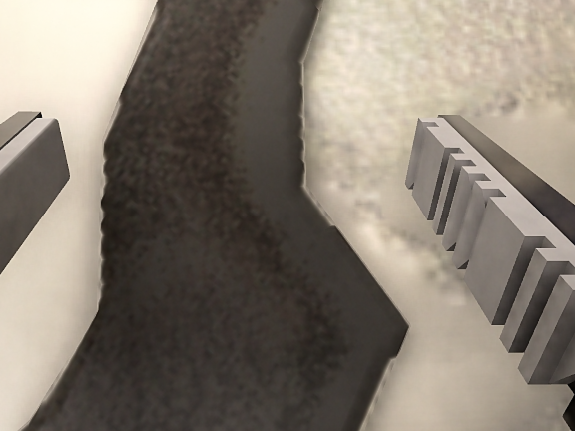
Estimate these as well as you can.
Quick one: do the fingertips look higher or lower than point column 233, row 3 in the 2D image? lower
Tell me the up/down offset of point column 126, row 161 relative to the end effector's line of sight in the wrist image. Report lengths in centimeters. down by 0.8 centimetres
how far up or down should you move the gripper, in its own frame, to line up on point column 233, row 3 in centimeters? up by 1.8 centimetres
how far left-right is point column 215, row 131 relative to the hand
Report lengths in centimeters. left by 0.6 centimetres
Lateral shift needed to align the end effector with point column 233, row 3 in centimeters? left by 0.2 centimetres
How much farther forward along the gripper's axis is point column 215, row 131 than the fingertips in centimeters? ~1.7 centimetres
